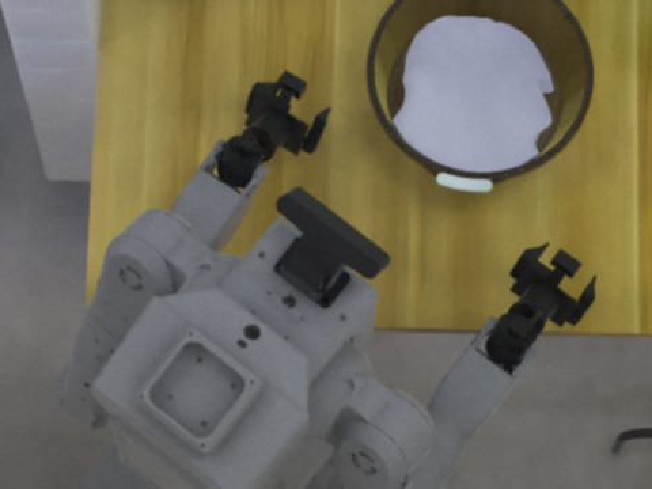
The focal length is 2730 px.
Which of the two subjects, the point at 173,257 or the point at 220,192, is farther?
the point at 220,192

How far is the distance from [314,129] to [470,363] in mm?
479

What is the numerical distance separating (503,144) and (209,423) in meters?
0.953

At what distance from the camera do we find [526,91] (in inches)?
177.54

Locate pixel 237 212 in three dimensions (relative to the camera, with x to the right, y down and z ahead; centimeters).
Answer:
(-14.0, -5.0, 430.2)

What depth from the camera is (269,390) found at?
3737 millimetres

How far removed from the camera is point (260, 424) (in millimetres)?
3731

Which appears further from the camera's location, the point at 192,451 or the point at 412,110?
the point at 412,110

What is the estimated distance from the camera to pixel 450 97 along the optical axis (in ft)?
14.748

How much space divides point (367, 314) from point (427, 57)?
30.14 inches

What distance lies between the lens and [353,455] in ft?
12.838

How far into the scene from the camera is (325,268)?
149.65 inches

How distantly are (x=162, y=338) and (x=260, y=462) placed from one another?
0.718ft

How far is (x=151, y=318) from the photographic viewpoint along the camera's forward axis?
3.766 metres

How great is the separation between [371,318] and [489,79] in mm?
710

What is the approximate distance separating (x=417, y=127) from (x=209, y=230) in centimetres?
41.3

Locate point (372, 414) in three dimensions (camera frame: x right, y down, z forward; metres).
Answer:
(0.067, 0.243, 3.885)

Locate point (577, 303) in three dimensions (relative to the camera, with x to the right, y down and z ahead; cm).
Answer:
(39.9, 9.4, 432.0)

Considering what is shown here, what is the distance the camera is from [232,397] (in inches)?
146.97

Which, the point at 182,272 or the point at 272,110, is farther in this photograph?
the point at 272,110

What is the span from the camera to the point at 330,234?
12.405ft
